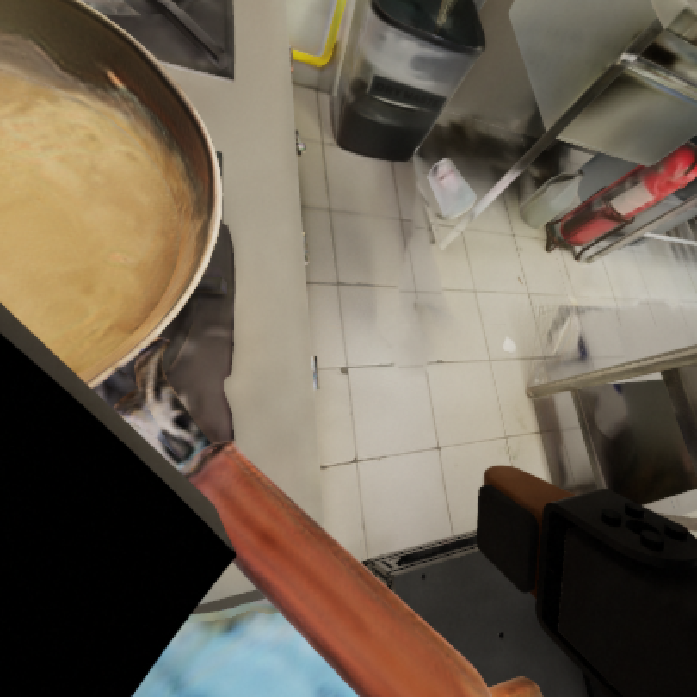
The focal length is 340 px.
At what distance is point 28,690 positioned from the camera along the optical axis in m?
0.017

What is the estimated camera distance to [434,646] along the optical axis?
112 mm

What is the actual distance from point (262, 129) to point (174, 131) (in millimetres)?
154

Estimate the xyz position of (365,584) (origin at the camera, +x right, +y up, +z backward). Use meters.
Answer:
(0.007, -0.080, -0.117)

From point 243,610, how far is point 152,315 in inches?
7.57

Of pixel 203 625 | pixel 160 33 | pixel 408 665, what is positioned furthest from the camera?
pixel 160 33

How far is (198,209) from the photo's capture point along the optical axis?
0.229 m

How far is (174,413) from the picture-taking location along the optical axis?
138mm

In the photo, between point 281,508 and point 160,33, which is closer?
point 281,508

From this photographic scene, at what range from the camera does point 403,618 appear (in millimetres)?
114

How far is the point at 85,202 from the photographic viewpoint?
0.236m

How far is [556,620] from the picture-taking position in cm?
8.6

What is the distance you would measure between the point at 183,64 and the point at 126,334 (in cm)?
30.2

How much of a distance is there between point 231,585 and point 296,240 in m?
0.287

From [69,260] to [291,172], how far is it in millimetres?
219

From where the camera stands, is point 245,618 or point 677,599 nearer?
point 677,599

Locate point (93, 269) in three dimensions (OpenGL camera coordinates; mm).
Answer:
(-153, 48, -225)

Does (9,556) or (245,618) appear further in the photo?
(245,618)

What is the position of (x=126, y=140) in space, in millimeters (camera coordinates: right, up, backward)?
(-153, 146, -257)

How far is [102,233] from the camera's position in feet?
0.763

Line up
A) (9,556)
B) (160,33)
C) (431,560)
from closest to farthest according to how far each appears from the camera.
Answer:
(9,556)
(160,33)
(431,560)

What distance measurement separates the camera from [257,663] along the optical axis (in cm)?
21.4

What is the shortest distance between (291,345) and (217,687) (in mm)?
222
